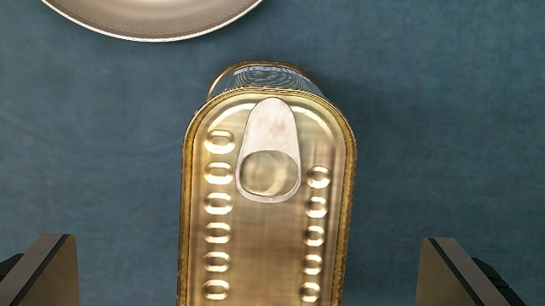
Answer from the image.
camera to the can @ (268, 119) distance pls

18.0 centimetres from the camera.

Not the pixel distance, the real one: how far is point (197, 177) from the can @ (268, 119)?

approx 2.9 centimetres

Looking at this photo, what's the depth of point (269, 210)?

About 18.9 centimetres from the camera.

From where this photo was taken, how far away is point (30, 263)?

It's roughly 12.4 centimetres from the lens.

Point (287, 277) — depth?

I'd estimate 19.5 centimetres.

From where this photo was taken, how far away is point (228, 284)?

19.5 centimetres.

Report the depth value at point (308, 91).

17.6 centimetres from the camera.

